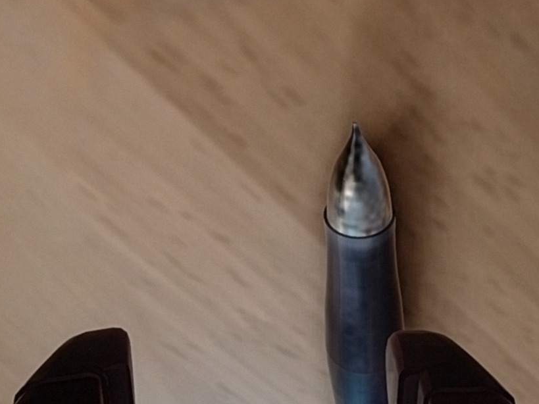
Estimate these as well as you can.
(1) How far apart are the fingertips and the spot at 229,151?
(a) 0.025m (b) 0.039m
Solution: b
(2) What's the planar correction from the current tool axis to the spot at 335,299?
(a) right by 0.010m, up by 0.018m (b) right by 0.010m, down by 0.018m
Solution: b
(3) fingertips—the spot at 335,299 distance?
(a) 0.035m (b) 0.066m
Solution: a
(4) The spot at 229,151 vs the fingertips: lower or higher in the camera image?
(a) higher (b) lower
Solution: a
